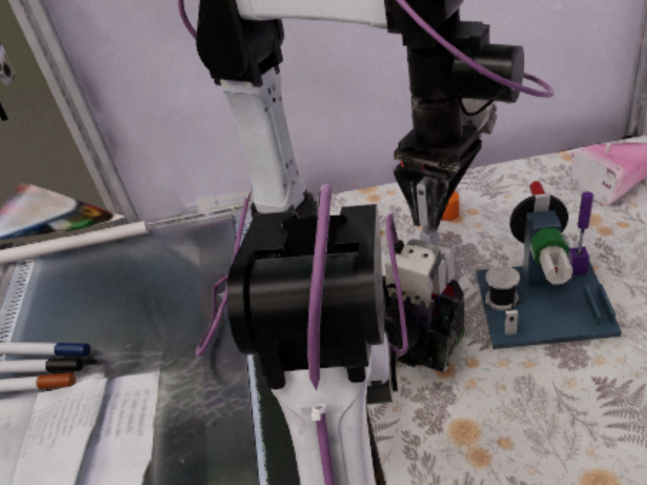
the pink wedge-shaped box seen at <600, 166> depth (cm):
105.6
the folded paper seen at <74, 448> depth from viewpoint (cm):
82.5
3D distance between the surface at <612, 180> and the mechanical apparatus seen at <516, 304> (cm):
33.1
